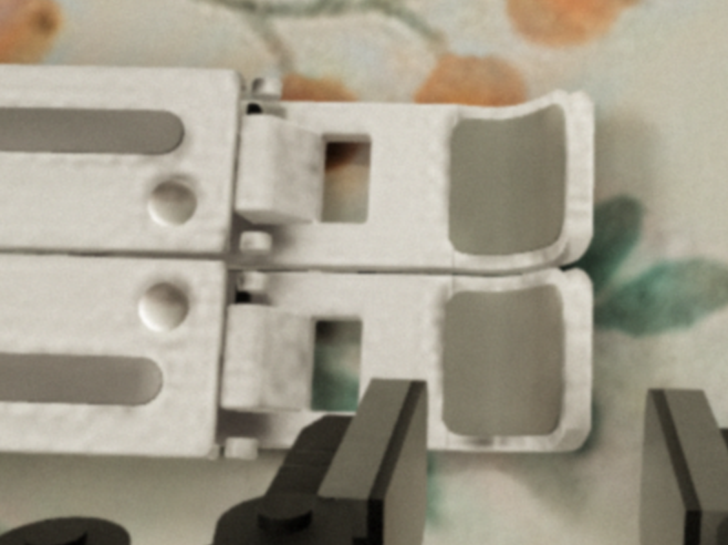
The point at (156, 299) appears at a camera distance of 19.5 cm.
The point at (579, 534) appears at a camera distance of 19.8 cm.
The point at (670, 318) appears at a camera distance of 20.1 cm.
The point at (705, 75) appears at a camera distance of 20.8 cm.
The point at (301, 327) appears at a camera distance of 20.2 cm.
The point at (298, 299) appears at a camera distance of 20.4 cm.
